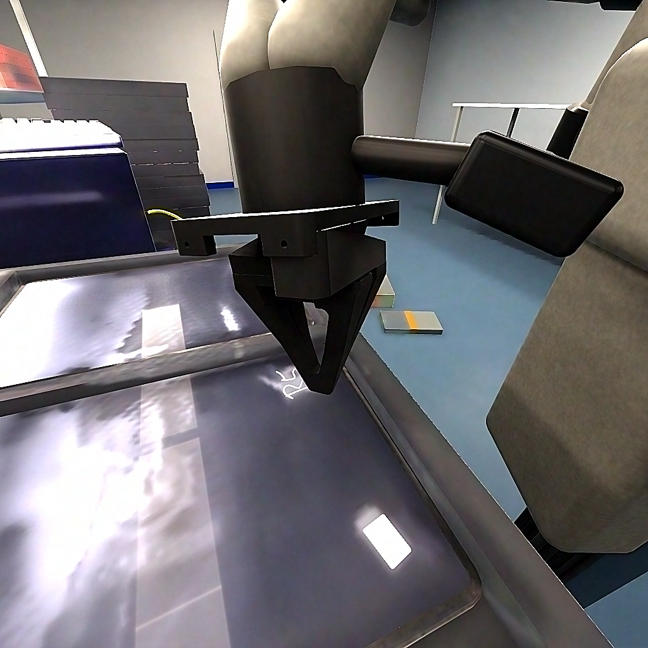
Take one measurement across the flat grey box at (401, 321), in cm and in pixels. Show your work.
True size ≈ 40.8 cm
Opposite edges: (381, 321), (439, 323)
Apparent size = √((439 - 381)² + (323 - 321)²) = 58 px
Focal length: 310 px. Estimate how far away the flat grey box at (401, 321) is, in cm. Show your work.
Distance = focal length · true size / apparent size = 310 · 40.8 / 58 = 218.1 cm
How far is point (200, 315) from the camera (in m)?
0.281
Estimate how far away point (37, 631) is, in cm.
11.3
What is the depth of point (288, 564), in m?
0.131
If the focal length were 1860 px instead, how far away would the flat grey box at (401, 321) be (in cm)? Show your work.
Distance = focal length · true size / apparent size = 1860 · 40.8 / 58 = 1308.4 cm
